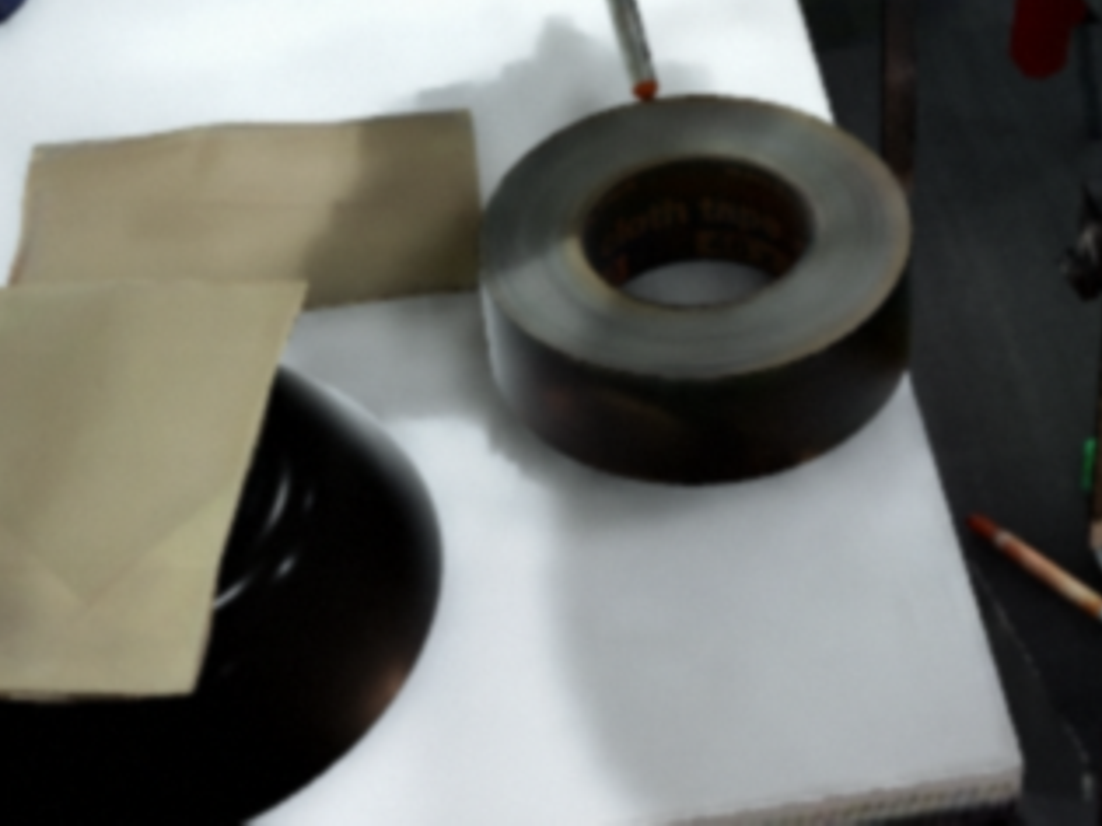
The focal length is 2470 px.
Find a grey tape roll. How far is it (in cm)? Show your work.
Location: (767, 355)
Opposite edges: (482, 290), (913, 290)
Size in the image = 913 - 482 = 431 px
Actual size ≈ 14.2 cm
Depth = focal length · actual size / size in the image = 2470 · 14.2 / 431 = 81.4 cm
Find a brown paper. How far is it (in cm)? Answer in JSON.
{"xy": [96, 565], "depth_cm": 70.0}
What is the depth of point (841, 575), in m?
0.780
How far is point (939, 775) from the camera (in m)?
0.721
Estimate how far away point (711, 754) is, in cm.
72.8
